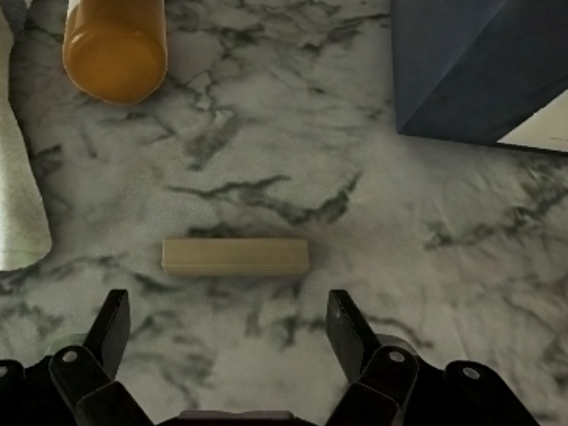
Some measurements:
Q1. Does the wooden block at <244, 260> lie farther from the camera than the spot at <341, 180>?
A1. Nope.

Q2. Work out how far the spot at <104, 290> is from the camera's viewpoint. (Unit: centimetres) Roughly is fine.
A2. Depth: 19 centimetres.

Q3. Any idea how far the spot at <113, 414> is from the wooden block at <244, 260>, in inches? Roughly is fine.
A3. Close to 4 inches.

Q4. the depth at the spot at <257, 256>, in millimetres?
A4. I'd say 190 millimetres.

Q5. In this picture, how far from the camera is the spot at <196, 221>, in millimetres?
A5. 216 millimetres, roughly.

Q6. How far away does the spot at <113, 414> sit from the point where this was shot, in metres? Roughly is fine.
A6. Roughly 0.08 metres.

